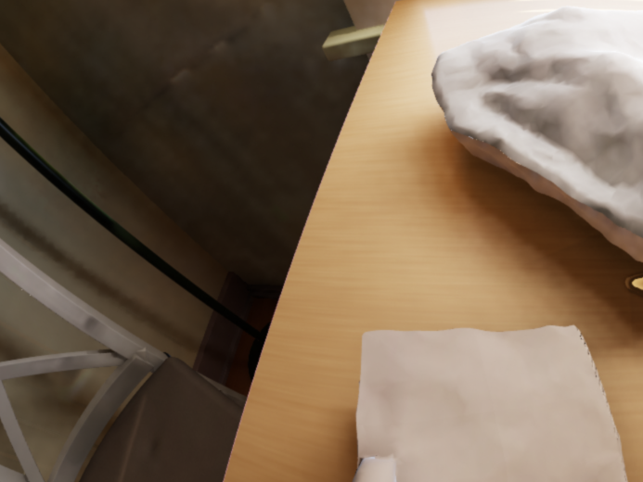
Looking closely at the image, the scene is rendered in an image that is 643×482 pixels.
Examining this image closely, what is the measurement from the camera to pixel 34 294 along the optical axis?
1.415 feet

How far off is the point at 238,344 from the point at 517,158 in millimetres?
1118

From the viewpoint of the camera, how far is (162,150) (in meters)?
0.750

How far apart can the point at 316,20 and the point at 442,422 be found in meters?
0.476

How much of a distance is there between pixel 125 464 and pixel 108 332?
193mm

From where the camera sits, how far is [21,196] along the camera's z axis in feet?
2.098

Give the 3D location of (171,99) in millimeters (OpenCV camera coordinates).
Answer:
(-252, -238, 624)

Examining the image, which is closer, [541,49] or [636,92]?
[636,92]

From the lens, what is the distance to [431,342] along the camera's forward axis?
10.0 centimetres

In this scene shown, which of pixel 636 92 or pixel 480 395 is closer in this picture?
pixel 480 395

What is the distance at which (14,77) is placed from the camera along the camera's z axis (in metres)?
0.601

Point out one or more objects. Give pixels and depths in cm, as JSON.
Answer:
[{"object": "long dark rod", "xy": [138, 247], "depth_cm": 65.7}]

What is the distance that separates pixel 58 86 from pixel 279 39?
1.598ft

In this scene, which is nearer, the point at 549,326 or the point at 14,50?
the point at 549,326

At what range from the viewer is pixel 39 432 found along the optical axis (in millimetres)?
620

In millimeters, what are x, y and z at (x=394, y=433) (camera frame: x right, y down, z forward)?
(16, 44, 84)

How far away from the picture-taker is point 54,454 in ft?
2.091

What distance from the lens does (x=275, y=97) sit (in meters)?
0.572
